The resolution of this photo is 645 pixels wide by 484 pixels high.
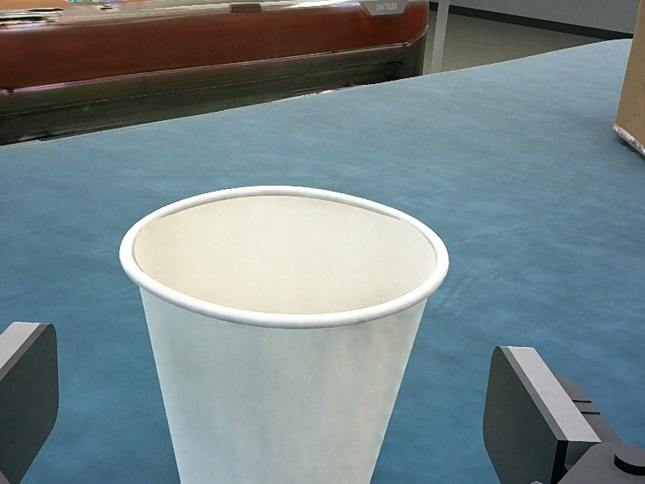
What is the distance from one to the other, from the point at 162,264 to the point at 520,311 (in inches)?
7.69

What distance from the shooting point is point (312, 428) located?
0.525 feet

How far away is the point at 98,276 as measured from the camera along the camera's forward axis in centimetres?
33.7

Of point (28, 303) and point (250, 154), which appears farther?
point (250, 154)

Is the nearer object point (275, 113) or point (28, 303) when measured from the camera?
point (28, 303)

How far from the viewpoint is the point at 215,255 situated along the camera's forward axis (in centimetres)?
20.4

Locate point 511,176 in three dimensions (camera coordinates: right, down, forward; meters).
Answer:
(0.127, -0.044, 0.502)

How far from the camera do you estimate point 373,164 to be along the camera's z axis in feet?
1.667

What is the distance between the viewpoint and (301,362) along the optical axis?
14.9 cm

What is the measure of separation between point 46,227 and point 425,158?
0.871ft

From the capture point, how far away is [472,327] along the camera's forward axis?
317 millimetres

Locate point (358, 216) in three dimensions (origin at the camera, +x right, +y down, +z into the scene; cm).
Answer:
(1.0, -0.7, 20.3)

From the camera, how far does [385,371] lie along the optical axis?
0.163 meters

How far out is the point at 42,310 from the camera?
0.307 m

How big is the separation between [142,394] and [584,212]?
0.986 ft

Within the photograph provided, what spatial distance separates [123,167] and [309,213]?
293 millimetres

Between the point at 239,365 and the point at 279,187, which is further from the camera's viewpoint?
the point at 279,187
